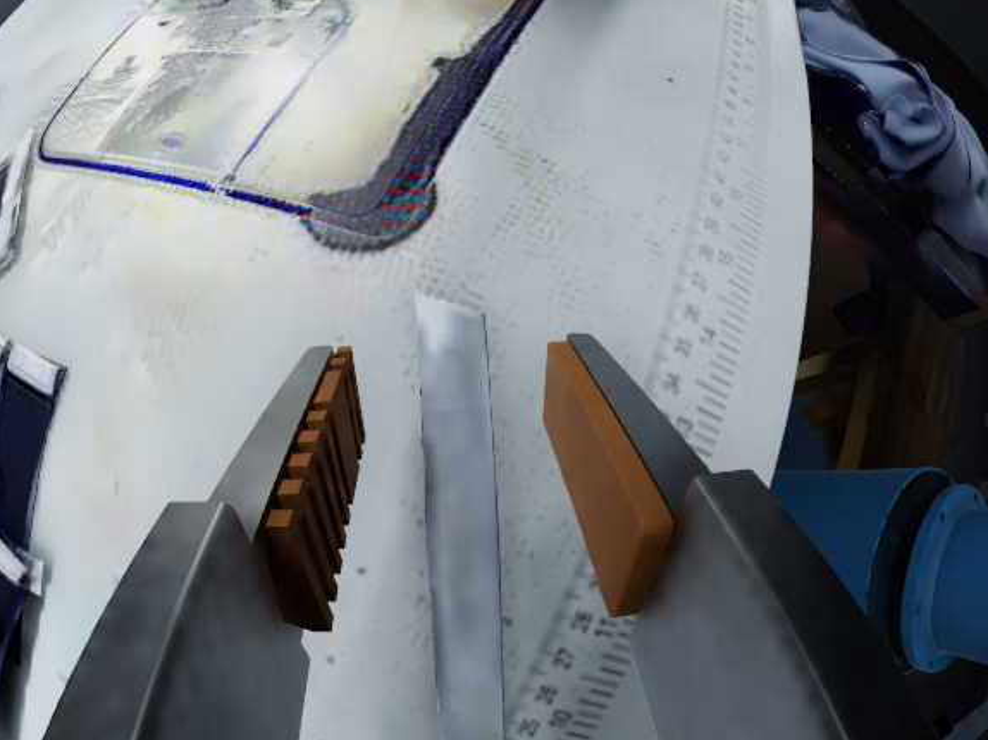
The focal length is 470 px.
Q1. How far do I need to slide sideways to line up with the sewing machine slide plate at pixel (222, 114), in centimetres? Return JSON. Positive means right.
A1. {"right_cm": -6.8}

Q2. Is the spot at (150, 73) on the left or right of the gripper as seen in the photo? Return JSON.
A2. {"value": "left"}

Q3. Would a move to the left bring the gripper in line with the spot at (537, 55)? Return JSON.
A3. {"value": false}

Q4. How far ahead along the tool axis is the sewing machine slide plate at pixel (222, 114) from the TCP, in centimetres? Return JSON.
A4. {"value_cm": 8.5}

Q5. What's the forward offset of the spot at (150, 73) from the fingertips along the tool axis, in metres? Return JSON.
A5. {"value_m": 0.110}

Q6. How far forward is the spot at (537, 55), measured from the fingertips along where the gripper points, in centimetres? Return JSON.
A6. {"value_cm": 9.6}

